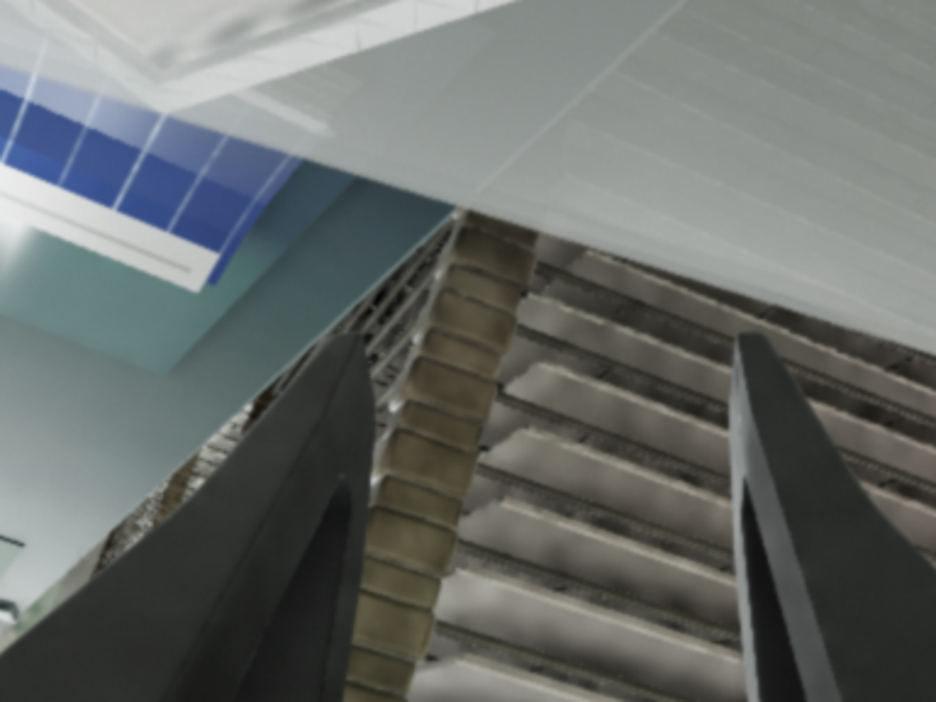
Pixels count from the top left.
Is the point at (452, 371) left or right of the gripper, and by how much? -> 47 mm left, approximately.
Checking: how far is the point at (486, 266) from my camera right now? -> About 443 mm from the camera.
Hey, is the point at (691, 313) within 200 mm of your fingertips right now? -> Nope.
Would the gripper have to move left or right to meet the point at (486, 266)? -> The point at (486, 266)? left.
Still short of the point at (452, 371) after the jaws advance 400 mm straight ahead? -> Nope.
